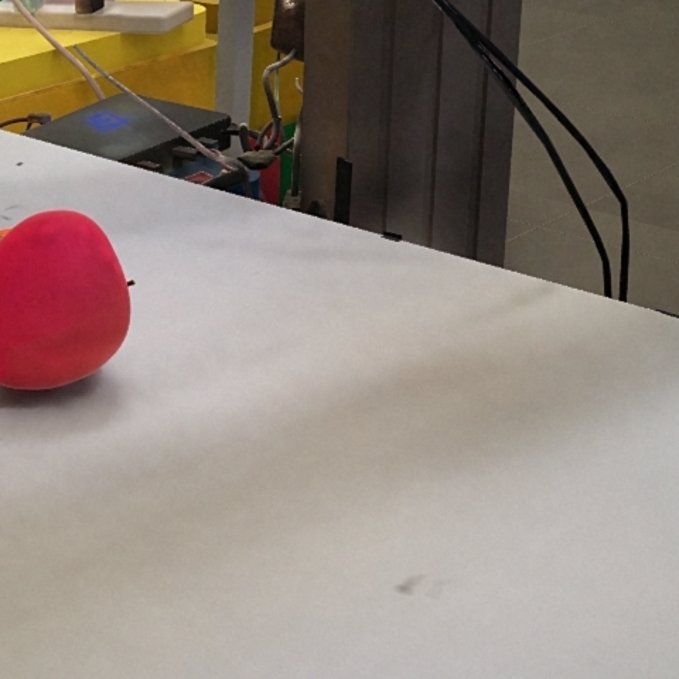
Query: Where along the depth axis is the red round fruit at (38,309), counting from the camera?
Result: ~89.1 centimeters
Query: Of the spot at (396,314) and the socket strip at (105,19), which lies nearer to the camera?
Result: The spot at (396,314)
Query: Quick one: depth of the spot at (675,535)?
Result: ~81.7 centimeters
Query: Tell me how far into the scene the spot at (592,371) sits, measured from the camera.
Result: ~97.5 centimeters
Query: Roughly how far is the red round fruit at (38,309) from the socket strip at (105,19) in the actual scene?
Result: ~161.3 centimeters
